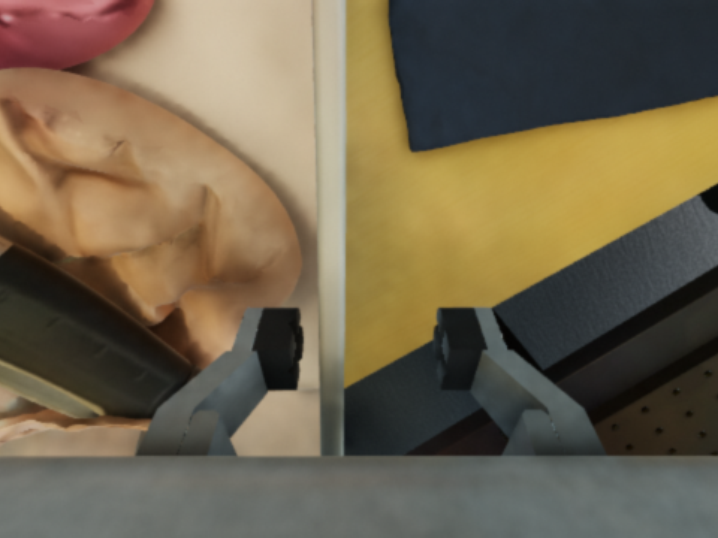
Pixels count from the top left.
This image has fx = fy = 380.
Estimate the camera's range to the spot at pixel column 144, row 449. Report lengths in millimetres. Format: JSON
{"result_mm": 75}
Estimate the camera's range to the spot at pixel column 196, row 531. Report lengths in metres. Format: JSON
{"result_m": 0.057}
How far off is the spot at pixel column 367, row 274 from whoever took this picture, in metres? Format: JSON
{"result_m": 0.266}
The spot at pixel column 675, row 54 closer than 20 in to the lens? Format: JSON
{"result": true}
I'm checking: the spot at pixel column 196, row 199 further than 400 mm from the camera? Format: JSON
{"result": false}
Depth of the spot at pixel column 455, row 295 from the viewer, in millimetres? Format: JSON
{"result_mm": 272}
